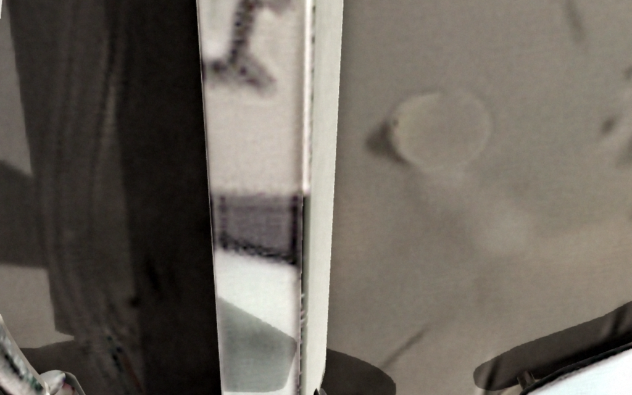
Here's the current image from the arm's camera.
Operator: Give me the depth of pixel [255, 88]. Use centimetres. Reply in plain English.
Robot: From the lens, pixel [255, 88] is about 9.3 cm away.
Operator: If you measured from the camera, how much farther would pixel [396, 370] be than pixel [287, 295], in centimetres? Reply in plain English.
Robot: The depth of pixel [396, 370] minus the depth of pixel [287, 295] comes out to 4.6 cm.
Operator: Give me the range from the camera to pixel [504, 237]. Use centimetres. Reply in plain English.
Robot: The distance from the camera to pixel [504, 237] is 13.9 cm.
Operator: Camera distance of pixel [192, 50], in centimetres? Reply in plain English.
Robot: Pixel [192, 50] is at a depth of 11.1 cm.
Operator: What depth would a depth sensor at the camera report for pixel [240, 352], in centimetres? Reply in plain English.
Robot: In this image, the depth of pixel [240, 352] is roughly 11.7 cm.
